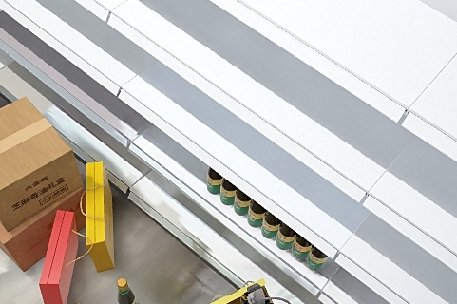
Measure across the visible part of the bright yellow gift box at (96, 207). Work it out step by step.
True size ≈ 43.1 cm
Endpoints: (94, 162), (99, 272)
Apparent size = √((99 − 94)² + (272 − 162)²) = 110 px
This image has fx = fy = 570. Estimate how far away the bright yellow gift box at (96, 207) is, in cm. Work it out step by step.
Depth = focal length × true size / apparent size = 570 × 43.1 / 110 = 223.3 cm
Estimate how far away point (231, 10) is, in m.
1.241
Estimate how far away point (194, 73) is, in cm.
152.3
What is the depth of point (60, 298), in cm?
201.6
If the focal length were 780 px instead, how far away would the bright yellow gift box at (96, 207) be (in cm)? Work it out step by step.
Depth = focal length × true size / apparent size = 780 × 43.1 / 110 = 305.6 cm
